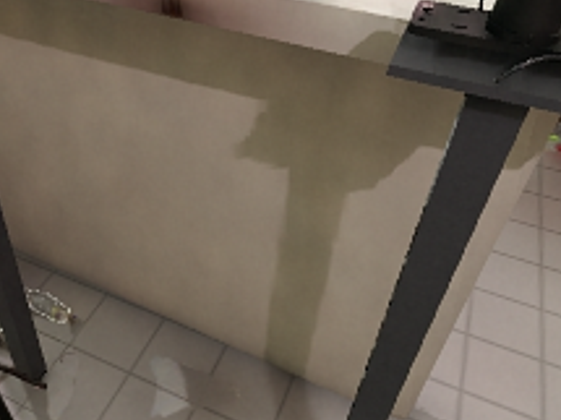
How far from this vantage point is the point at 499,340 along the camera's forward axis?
72.96 inches

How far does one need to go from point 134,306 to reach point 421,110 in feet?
3.624

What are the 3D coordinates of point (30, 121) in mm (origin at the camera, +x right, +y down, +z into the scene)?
(-662, -235, 1387)

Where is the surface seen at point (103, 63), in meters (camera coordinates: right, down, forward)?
(-0.394, -0.324, 1.179)

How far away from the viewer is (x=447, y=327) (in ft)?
4.265

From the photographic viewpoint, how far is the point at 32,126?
139.6 cm

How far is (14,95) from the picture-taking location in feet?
4.422

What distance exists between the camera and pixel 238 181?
49.13 inches

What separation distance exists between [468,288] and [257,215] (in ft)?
1.500

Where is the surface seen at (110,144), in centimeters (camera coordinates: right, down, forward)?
(-42.1, -16.2, 132.8)

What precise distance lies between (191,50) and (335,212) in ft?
1.456

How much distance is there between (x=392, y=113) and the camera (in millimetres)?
1017

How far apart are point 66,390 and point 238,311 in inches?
20.37

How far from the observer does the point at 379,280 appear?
1.276m

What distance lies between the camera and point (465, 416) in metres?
1.647

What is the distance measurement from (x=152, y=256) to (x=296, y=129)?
2.134 feet

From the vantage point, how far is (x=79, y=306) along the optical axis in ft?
5.537

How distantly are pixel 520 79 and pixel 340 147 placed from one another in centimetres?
55.0
